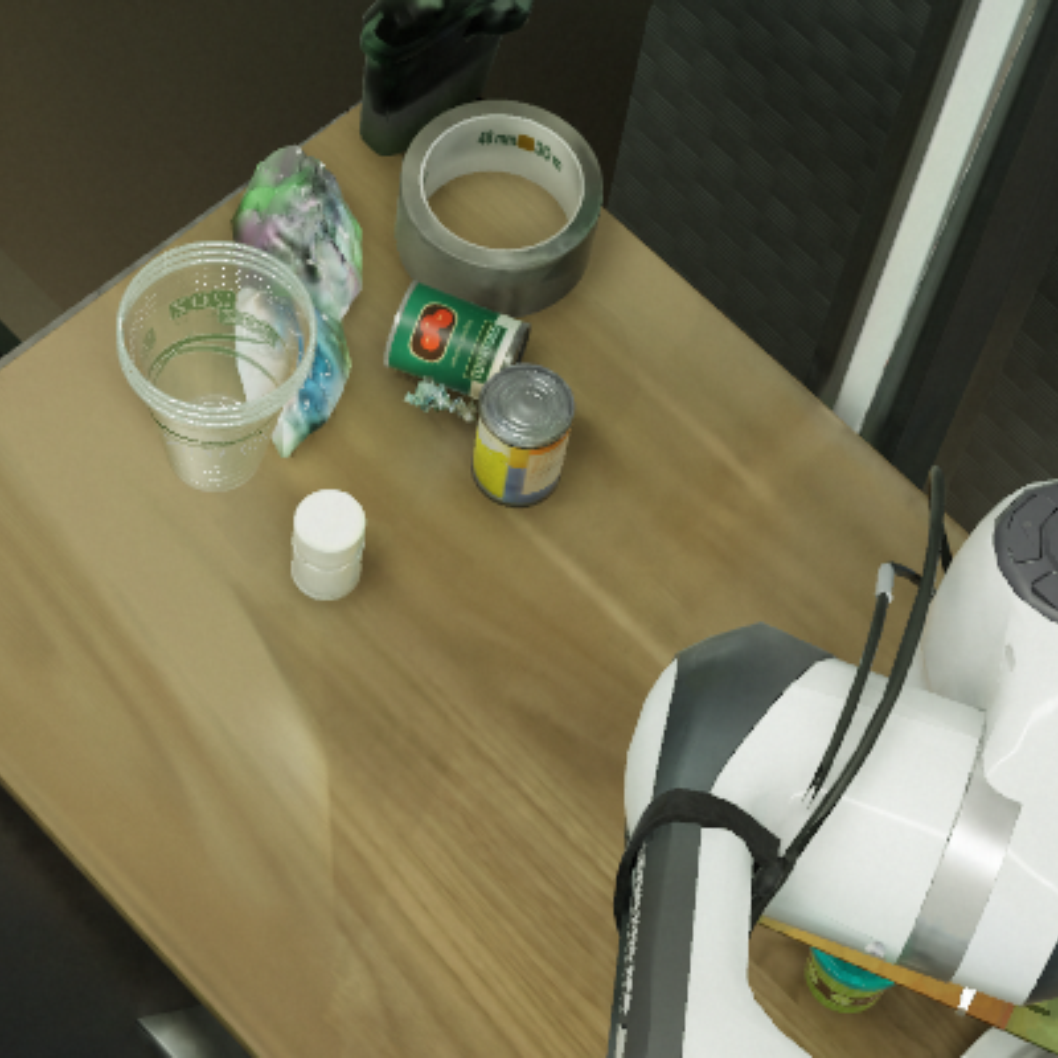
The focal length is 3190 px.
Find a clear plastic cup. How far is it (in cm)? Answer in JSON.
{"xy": [231, 342], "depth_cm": 158.4}
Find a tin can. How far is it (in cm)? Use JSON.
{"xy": [522, 477], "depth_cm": 158.1}
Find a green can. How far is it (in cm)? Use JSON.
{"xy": [437, 345], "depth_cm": 160.6}
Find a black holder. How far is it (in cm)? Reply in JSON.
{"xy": [395, 112], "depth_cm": 166.7}
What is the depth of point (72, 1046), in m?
2.354
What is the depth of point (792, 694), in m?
1.101
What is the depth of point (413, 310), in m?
1.609
